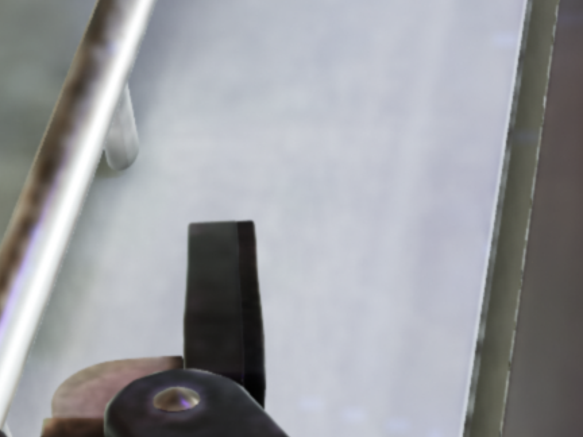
- The spot at 409,390 closer than 400 mm to the lens? (Y/N)
- Y
- Can you tell if the spot at 49,10 is closer to the camera than the spot at 19,289? (Y/N)
- N
- Measure how far the spot at 275,43 and the spot at 568,41 are from each other. (Unit: millimetres) Reply in plain English.
- Measured point to point, the spot at 275,43 and the spot at 568,41 are 61 mm apart.
- How much distance separates the camera from the spot at 568,41, in millimetres? Reply in plain English.
- Looking through the camera, the spot at 568,41 is about 304 mm away.
- What distance is there between the spot at 553,192 and the spot at 409,390, in millimetres? Reply in plain English.
- The Euclidean distance from the spot at 553,192 to the spot at 409,390 measures 47 mm.
